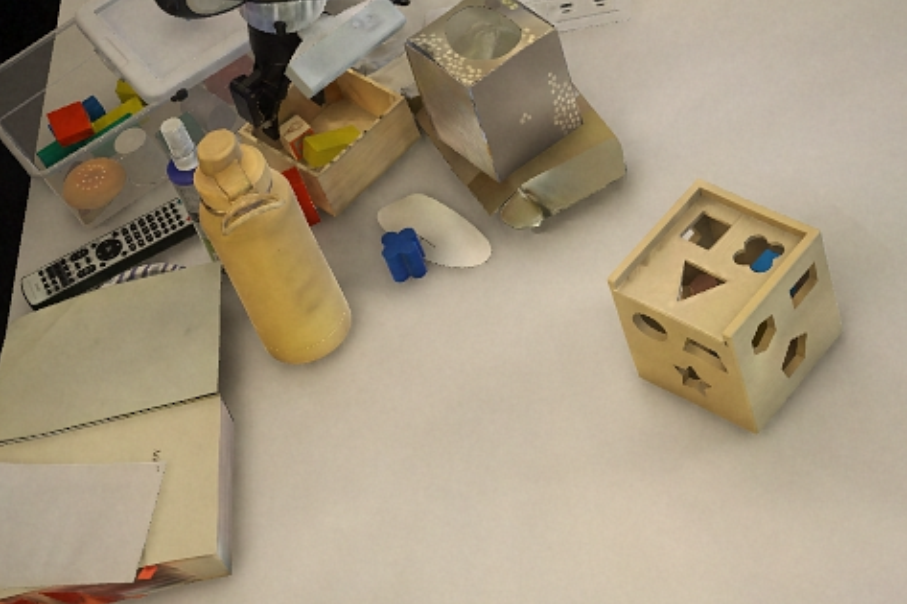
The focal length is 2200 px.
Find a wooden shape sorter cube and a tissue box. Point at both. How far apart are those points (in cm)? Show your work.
Wooden shape sorter cube: pixel (743, 399), depth ≈ 195.6 cm
Tissue box: pixel (465, 83), depth ≈ 210.7 cm
Offset in the image plane ≈ 39.2 cm
Depth offset = 210.7 − 195.6 = 15.1 cm
Total distance = √(offset in the image plane² + depth offset²) = √(39.2² + 15.1²) = 42.0 cm
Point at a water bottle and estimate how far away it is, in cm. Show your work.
Position in the image: (277, 292)
Opposite edges: (236, 289), (320, 247)
Span in pixels = √((320 − 236)² + (289 − 247)²) = 94 px
True span ≈ 9.0 cm
Depth = focal length × true span ÷ span in pixels = 2200 × 9.0 ÷ 94 = 210.6 cm
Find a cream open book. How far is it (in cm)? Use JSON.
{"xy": [163, 323], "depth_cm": 220.3}
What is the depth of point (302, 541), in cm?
204.2
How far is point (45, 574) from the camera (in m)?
2.033
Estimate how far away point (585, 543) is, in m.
1.963
